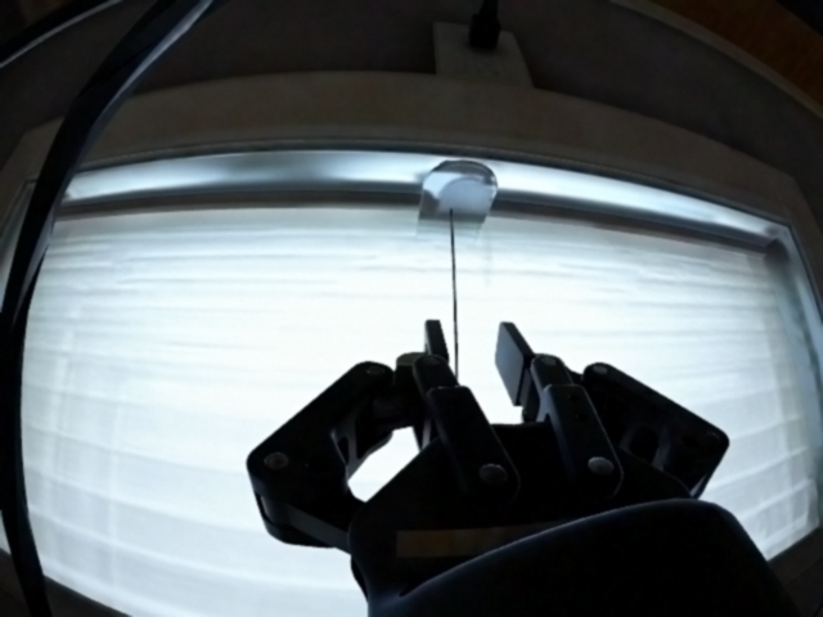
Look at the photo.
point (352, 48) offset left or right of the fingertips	2.8 inches to the left
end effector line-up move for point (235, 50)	7.1 inches to the left; 7.9 inches up
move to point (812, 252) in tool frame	14.1 inches to the right; 1.8 inches up; 2.3 inches forward
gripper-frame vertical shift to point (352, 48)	7.3 inches up
